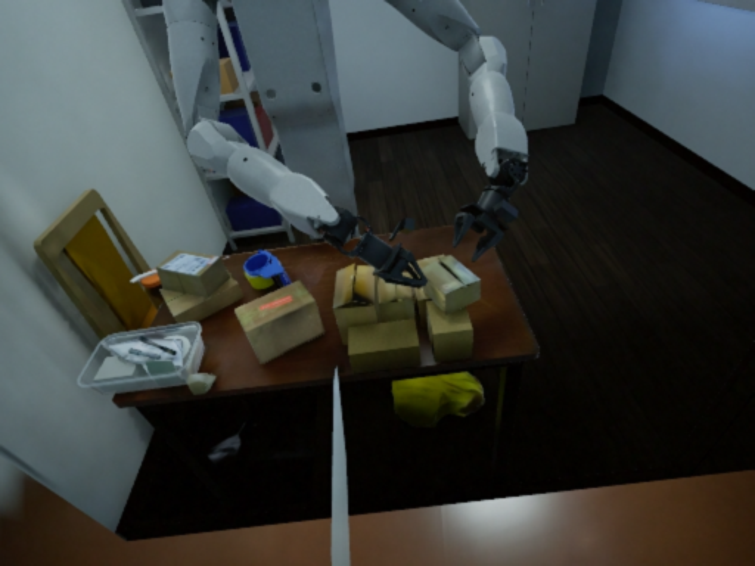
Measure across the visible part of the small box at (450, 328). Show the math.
Physical size ~ 9.0 cm
Edges: (429, 331), (471, 326)
Apparent size = sqrt((471 - 429)**2 + (331 - 326)**2) = 42 px
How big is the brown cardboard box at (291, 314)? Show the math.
Physical size ~ 17.2 cm
Edges: (247, 336), (316, 303)
Apparent size = sqrt((316 - 247)**2 + (336 - 303)**2) = 76 px
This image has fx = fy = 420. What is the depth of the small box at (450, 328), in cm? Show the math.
Depth = focal length * physical size / apparent size = 420 * 9.0 / 42 = 90.0 cm
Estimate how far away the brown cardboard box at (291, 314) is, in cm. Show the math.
Depth = focal length * physical size / apparent size = 420 * 17.2 / 76 = 95.1 cm
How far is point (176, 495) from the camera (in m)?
1.566
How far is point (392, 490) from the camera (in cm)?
148.0
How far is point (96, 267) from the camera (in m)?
1.424
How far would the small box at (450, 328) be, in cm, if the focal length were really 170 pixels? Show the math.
Depth = focal length * physical size / apparent size = 170 * 9.0 / 42 = 36.4 cm
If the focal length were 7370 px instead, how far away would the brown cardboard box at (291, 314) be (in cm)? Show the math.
Depth = focal length * physical size / apparent size = 7370 * 17.2 / 76 = 1667.9 cm
